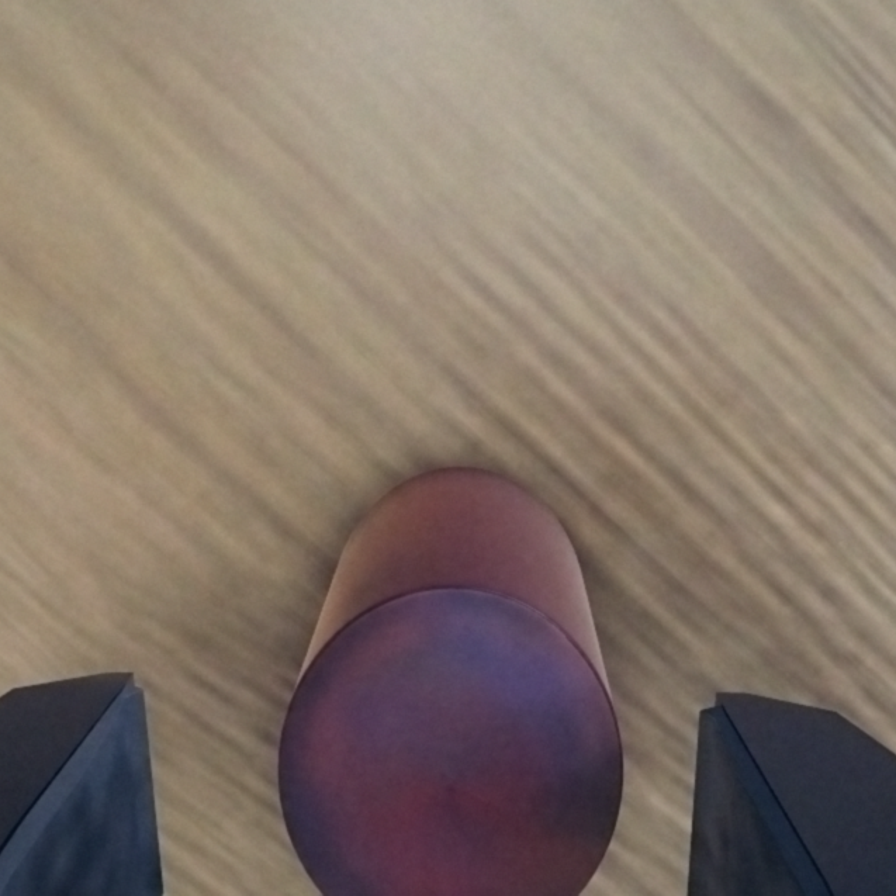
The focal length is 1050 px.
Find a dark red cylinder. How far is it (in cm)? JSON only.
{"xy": [515, 786], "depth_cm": 10.2}
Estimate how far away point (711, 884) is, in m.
0.093
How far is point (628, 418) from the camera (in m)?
0.133
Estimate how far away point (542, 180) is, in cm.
12.5
